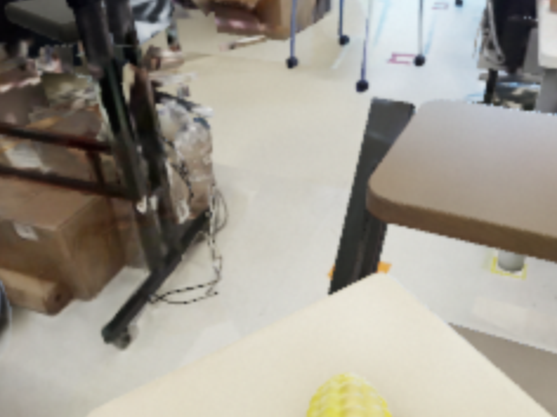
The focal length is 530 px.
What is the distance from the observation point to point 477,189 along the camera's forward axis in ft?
0.932

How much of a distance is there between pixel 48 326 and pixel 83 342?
12.1 centimetres

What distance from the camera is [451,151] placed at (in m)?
0.321

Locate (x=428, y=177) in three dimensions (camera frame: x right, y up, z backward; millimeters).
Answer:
(86, 16, -297)

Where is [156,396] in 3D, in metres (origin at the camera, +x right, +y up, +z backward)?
(-0.047, -0.075, -0.207)

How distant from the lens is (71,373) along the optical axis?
122.8 centimetres

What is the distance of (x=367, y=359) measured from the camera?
0.702 feet

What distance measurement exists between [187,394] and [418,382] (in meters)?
0.091

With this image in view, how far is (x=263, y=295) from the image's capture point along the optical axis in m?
1.401

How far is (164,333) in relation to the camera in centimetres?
131.2

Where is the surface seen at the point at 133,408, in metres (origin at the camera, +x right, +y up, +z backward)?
(-0.055, -0.078, -0.204)

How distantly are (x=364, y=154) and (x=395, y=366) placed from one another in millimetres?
202

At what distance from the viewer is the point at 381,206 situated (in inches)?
11.24

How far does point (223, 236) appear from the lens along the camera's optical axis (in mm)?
1624

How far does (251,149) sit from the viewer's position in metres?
2.073
